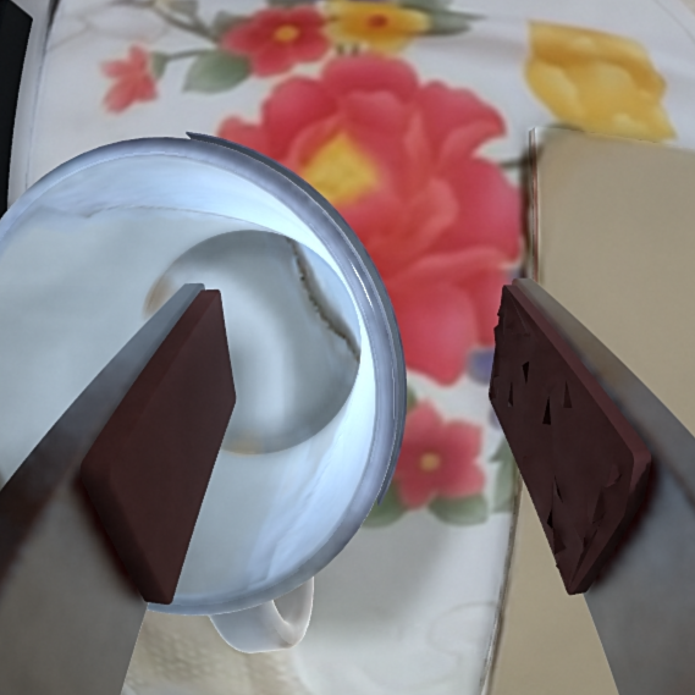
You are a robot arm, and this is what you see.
### Depth estimate for the surface at <115, 290>, please. I need it in cm.
about 12.1 centimeters

### Tell me how far it is between the surface at <288, 463> and the surface at <142, 274>. I need it in cm.
about 7.1 centimeters

### Distance of the surface at <591, 318> from the lens, in cm?
about 15.5 centimeters

### Which is closer to the camera if you compare the surface at <6, 83> and the surface at <617, 442>?
the surface at <617, 442>

### Does the surface at <142, 274> fall at a range of less than 6 centimeters from the camera? (yes/no)
no

### From the camera, how far is the surface at <43, 283>, in cm?
about 8.6 centimeters

